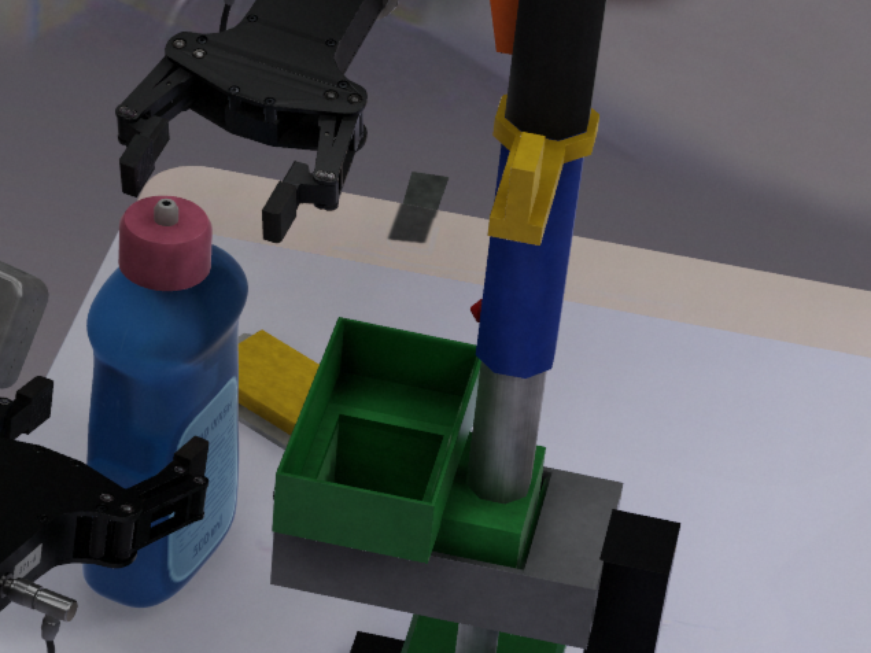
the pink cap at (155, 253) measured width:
37mm
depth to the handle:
957mm
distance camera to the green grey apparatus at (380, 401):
1139mm
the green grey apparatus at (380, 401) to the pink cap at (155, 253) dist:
119mm
